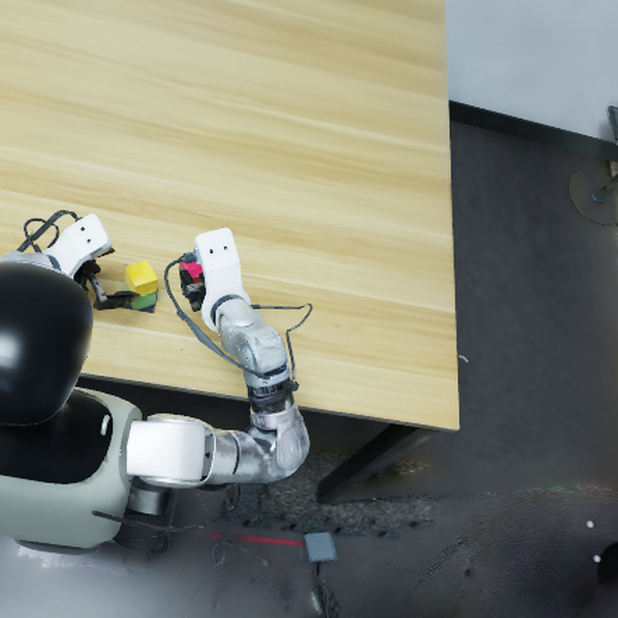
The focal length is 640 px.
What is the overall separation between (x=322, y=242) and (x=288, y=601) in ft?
3.24

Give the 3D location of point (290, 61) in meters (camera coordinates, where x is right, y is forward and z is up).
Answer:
(-0.046, 1.425, 0.494)

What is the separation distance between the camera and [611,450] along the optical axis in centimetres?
213.3

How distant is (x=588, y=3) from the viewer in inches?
88.32

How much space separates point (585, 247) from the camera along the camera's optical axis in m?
2.53

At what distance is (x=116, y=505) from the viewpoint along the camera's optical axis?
664 mm

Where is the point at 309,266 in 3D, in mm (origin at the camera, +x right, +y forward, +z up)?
(-3, 1197, 66)

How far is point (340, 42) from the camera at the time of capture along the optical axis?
1.49 m

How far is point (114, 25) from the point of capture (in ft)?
4.39

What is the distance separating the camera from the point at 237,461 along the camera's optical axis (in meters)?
0.72

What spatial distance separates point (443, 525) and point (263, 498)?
0.55m

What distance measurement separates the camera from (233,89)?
4.416 feet

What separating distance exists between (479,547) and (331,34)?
1.42 meters

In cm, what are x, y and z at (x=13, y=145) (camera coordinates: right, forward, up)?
(-52.1, 114.4, 27.5)

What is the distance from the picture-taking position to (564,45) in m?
2.37
